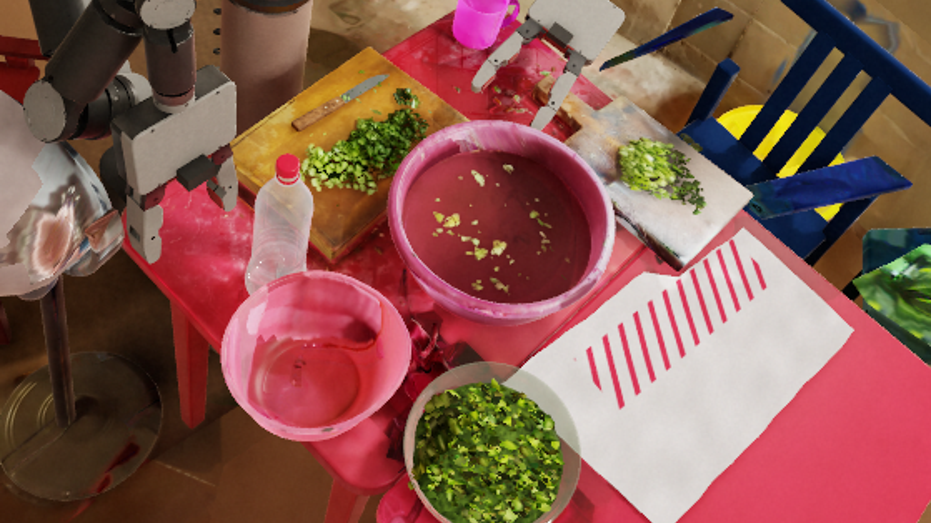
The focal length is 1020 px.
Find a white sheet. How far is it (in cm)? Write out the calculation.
Position in the image: (697, 392)
Opposite edges: (614, 295), (760, 434)
Size in the image = sqrt((760 - 614)^2 + (434 - 295)^2) = 202 px
True size: about 30.7 cm
Depth = focal length * true size / size in the image = 1020 * 30.7 / 202 = 155.0 cm
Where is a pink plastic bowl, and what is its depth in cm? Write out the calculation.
Position in the image: (317, 378)
Opposite edges: (251, 415), (376, 290)
Size in the image = sqrt((376 - 251)^2 + (415 - 290)^2) = 177 px
True size: about 24.2 cm
Depth = focal length * true size / size in the image = 1020 * 24.2 / 177 = 139.5 cm
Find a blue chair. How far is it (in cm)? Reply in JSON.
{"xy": [796, 194], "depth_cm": 209.1}
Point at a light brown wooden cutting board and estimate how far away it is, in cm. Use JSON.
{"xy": [275, 139], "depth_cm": 164.0}
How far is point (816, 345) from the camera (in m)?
1.68
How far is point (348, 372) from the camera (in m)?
1.45
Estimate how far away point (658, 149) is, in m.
1.80
